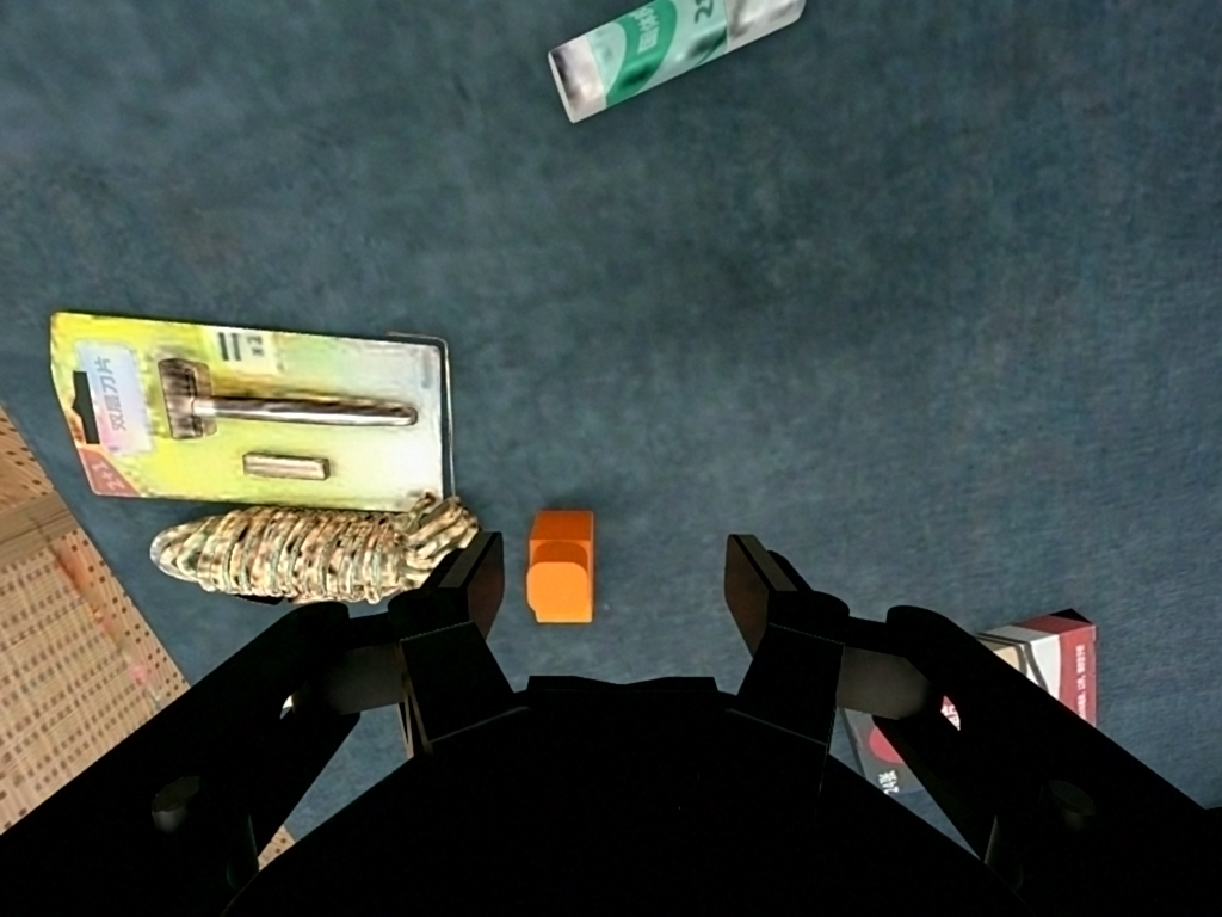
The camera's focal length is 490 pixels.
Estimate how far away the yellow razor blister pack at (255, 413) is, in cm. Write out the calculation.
Physical size ≈ 19.2 cm
Opposite edges: (60, 402), (441, 425)
Apparent size = sqrt((441 - 60)^2 + (425 - 402)^2) = 382 px
Distance = focal length * physical size / apparent size = 490 * 19.2 / 382 = 24.6 cm
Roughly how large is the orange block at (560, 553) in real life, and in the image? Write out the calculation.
Physical size ≈ 6.4 cm
Opposite edges: (560, 511), (560, 622)
Apparent size = 622 - 511 = 111 px
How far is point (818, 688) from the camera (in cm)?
7.0
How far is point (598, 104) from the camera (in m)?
0.207
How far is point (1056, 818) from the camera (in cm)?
5.9
